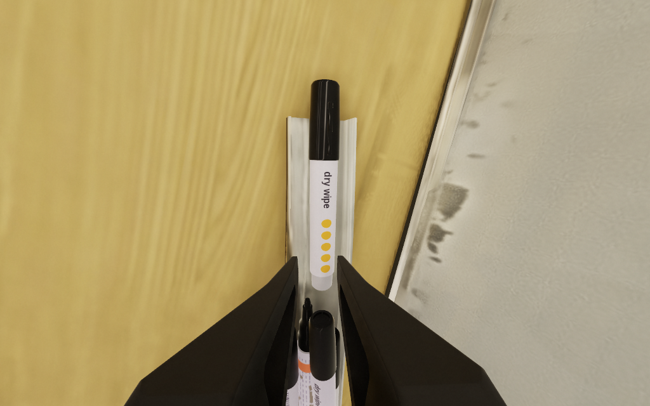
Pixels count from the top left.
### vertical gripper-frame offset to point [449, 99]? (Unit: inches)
up 3.4

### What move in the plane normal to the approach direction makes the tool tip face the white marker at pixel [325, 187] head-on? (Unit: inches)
right 0.2, then up 1.5

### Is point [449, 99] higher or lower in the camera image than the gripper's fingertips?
higher

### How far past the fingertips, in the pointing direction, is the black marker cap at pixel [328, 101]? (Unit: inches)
1.2

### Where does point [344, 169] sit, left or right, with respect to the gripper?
right

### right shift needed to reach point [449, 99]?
yep

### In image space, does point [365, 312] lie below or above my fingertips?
below

